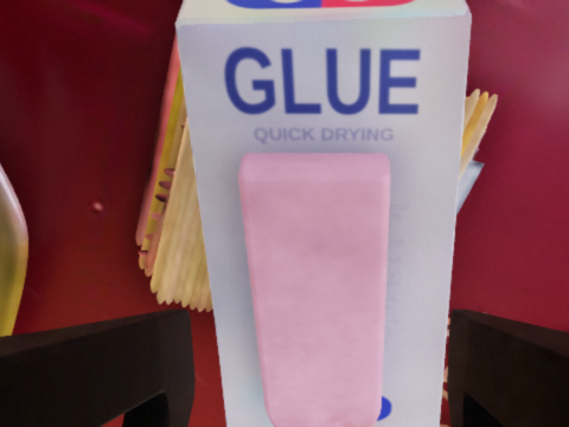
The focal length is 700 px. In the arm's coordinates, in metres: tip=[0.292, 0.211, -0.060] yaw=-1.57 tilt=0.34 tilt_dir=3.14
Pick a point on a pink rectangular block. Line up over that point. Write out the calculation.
Pink rectangular block: at (311, 338)
Where the gripper would land: (324, 281)
Error right in the picture ≈ -0.003 m
Error up in the picture ≈ -0.014 m
Picture right, in the arm's axes = (cos(yaw), sin(yaw)) = (cos(-1.57), sin(-1.57)) = (0.001, -1.000)
Picture up, in the arm's axes = (-sin(yaw), cos(yaw)) = (1.000, 0.001)
Move = error right × picture right + error up × picture up = -0.003 × (0.001, -1.000) + (-0.014) × (1.000, 0.001) = (-0.014, 0.003) m
Goal = tip + move = (0.292, 0.211) + (-0.014, 0.003) = (0.278, 0.214) m
Distance to move = √((-0.014)² + 0.003²) = 0.014 m
Lined up before moving (within 0.02 m)? 0.014 < 0.02, so yes
